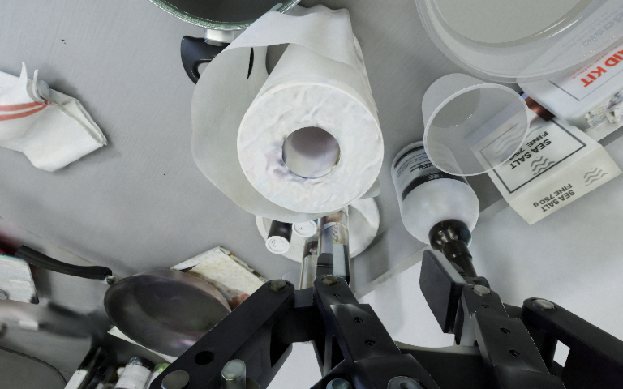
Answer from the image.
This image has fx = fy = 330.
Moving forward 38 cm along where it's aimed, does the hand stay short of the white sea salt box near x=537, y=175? no
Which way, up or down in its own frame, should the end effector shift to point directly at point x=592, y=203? down
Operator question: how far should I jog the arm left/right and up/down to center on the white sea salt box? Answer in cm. 20.3 to the right, then 0.5 up
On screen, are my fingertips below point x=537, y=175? yes
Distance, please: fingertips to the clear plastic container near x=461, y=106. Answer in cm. 40.3
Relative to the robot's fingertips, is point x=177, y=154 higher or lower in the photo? higher
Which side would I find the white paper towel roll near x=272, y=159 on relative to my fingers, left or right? left
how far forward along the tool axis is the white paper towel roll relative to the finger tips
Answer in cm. 8.1
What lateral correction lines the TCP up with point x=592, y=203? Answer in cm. 27.2 to the right
